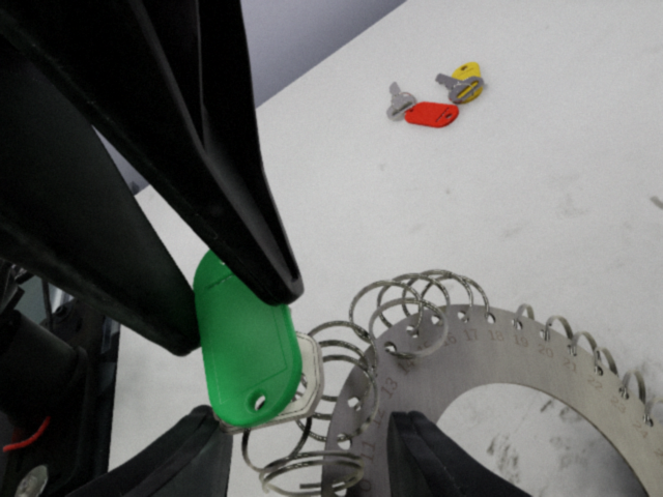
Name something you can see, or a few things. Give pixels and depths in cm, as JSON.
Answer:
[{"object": "grey round keyring", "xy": [496, 352], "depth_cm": 19.8}, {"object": "key", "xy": [460, 81], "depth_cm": 46.1}]

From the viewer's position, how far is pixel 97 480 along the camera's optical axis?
0.311 feet

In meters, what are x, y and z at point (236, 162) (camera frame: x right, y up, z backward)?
(-0.021, 0.019, -0.138)

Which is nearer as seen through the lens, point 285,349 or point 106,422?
point 285,349

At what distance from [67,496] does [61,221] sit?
0.050 meters

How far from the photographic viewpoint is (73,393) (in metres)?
0.449

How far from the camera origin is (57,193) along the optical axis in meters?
0.120

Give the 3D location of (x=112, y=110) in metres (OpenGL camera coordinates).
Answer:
(-0.033, 0.021, -0.096)

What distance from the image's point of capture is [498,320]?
0.208 meters

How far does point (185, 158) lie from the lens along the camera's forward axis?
10.3cm

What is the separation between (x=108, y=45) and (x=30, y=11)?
0.010 metres

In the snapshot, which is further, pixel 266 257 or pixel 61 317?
pixel 61 317

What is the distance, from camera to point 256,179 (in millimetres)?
137

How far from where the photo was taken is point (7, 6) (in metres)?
0.083

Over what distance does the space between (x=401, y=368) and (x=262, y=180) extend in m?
0.072

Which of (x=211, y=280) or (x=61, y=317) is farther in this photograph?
(x=61, y=317)

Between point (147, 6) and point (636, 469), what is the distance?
0.190 metres

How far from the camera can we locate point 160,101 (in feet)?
0.315
